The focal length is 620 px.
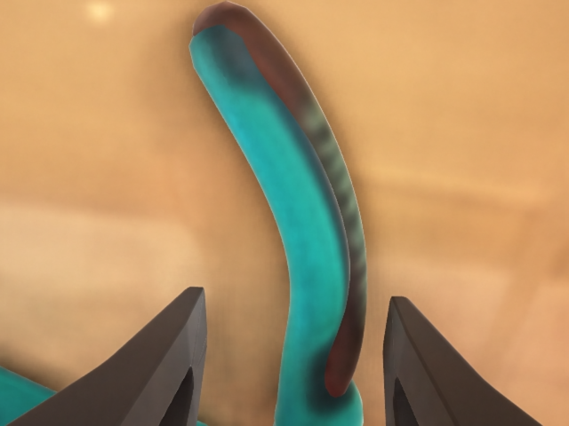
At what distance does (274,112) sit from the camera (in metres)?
0.095

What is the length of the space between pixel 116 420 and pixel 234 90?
5.0cm

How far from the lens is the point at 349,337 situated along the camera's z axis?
11.4 centimetres

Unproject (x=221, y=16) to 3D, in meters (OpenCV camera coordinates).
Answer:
(-0.009, -0.029, 0.092)

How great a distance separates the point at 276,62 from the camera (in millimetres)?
95

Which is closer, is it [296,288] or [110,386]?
[110,386]

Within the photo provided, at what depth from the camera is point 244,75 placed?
93mm

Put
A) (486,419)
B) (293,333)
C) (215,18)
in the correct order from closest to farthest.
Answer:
1. (486,419)
2. (215,18)
3. (293,333)

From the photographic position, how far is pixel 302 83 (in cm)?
9.8

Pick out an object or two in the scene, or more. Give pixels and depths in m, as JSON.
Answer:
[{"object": "teal handled pliers", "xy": [315, 390], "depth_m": 0.117}]

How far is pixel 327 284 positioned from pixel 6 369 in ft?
0.260

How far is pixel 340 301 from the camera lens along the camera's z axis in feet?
0.358

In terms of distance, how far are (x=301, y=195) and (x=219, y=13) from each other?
0.100 feet

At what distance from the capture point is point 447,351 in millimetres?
89

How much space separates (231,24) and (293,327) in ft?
0.179

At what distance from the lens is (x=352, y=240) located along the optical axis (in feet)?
0.357

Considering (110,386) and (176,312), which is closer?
(110,386)

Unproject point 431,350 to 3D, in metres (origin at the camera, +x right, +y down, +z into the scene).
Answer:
(0.021, 0.020, 0.089)
